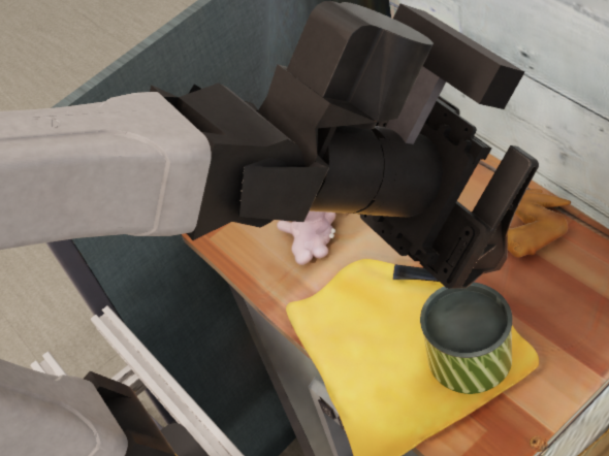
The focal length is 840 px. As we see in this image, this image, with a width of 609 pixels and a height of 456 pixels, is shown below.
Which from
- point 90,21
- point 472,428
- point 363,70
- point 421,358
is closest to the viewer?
point 363,70

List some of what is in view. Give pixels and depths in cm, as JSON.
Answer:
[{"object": "open tin can", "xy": [471, 340], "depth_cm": 62.7}, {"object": "yellow cloth", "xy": [349, 345], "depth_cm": 70.3}]

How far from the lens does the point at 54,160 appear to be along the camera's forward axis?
36.3cm

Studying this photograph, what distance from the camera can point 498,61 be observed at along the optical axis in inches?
19.10

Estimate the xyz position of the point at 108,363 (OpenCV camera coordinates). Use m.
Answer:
(-0.330, 0.229, 1.410)

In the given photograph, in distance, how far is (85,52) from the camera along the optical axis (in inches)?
79.73

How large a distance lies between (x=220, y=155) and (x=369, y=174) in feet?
0.389

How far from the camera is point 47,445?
0.463m

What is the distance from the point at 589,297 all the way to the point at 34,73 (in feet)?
5.399

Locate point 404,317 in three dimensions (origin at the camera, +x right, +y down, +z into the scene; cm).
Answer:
(8.3, 7.5, 71.0)

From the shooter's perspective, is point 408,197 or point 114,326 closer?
point 408,197

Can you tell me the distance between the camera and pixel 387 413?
0.657 metres

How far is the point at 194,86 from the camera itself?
45.6 centimetres

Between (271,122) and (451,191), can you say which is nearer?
(271,122)

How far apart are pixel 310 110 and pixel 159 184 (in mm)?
102

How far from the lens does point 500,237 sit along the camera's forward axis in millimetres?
594

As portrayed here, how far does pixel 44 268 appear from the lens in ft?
5.187
